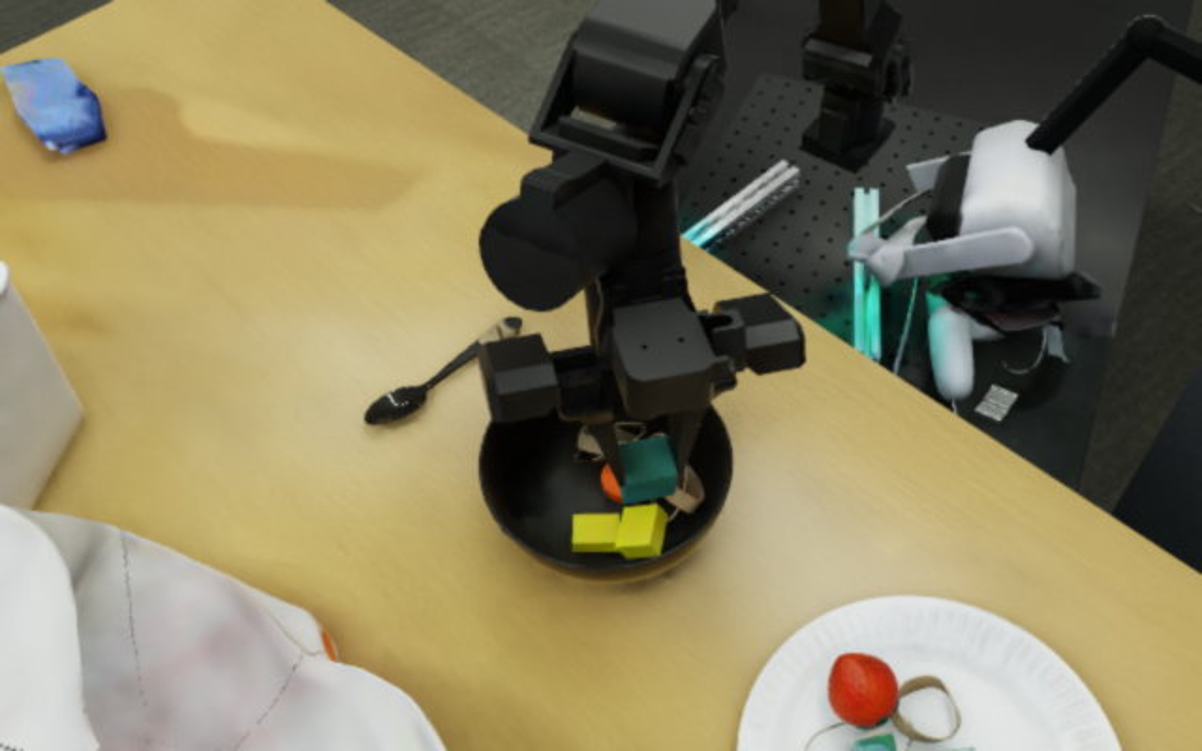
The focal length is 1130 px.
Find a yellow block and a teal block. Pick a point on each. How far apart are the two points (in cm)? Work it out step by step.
Yellow block: at (648, 537), depth ≈ 76.3 cm
Teal block: at (645, 479), depth ≈ 69.5 cm
Offset in the image plane ≈ 4.6 cm
Depth offset = 76.3 − 69.5 = 6.8 cm
Distance = √(offset in the image plane² + depth offset²) = √(4.6² + 6.8²) = 8.2 cm
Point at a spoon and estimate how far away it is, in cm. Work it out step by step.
Location: (408, 398)
Edge pixels: (366, 424), (522, 324)
Apparent span = √((522 − 366)² + (424 − 324)²) = 185 px
True span ≈ 15.2 cm
Depth = focal length × true span ÷ apparent span = 1130 × 15.2 ÷ 185 = 92.8 cm
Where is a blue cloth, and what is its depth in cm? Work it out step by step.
Location: (76, 111)
Edge pixels: (19, 116), (91, 90)
Apparent span = √((91 − 19)² + (116 − 90)²) = 77 px
True span ≈ 7.5 cm
Depth = focal length × true span ÷ apparent span = 1130 × 7.5 ÷ 77 = 110.1 cm
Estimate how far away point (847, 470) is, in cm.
82.7
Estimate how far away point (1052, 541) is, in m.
0.78
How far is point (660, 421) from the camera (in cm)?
82.9
